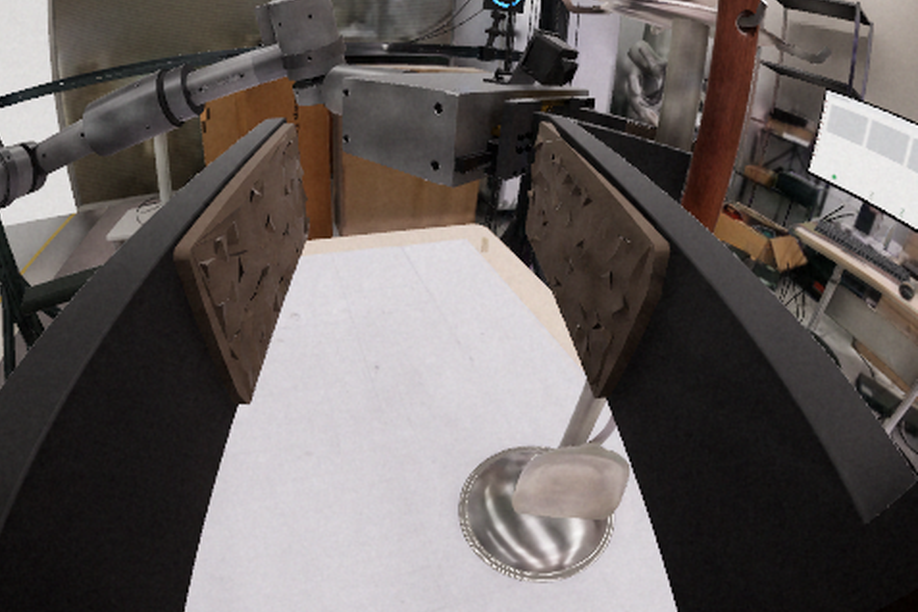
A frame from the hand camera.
Operator: Do I correct left or right to get aligned with the wooden-handled utensil at (701, 185)? Answer in JSON.
Robot: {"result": "right"}
Operator: Estimate how far pixel (435, 129) sits to the left or right of the gripper tips. (Unit: millimeters) Answer in JSON. Use signs: + is right.
Robot: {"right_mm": 10}
Operator: fingers to pixel (553, 64) how far
(Unit: millimeters) Answer in JSON.
Robot: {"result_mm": 155}
Operator: For alignment with pixel (439, 553), what lateral step should the arm take? (Unit: millimeters) Answer in JSON. Count right as positive.
Robot: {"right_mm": 15}
Operator: How much approach distance remains between the fingertips and the wooden-handled utensil at (701, 185)? (Unit: millimeters) Answer in JSON.
Robot: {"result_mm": 43}
